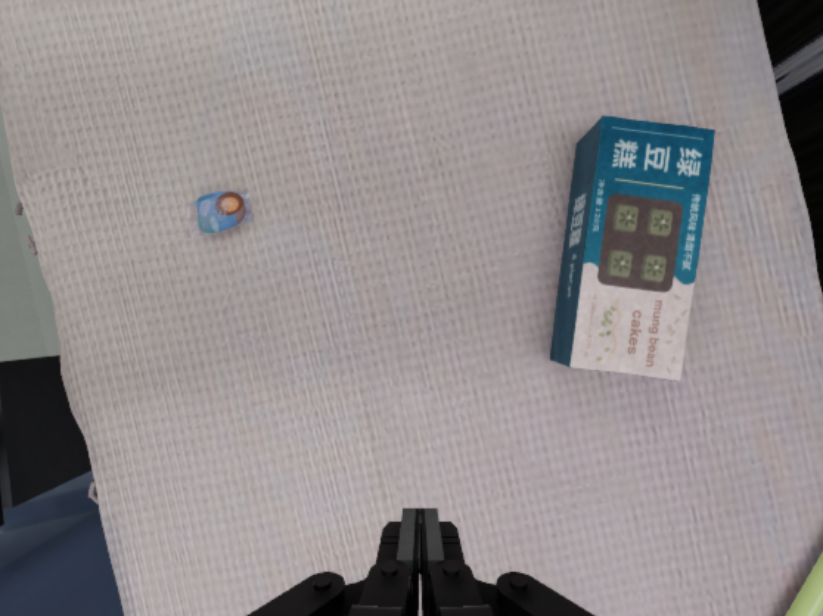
[INFO] gap fingertips the small blue packet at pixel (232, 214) (millimetres): 335
[INFO] sideways move to point (676, 280) (millimetres; count right as positive): 211
[INFO] Aim at point (642, 192) image vertical direction: up
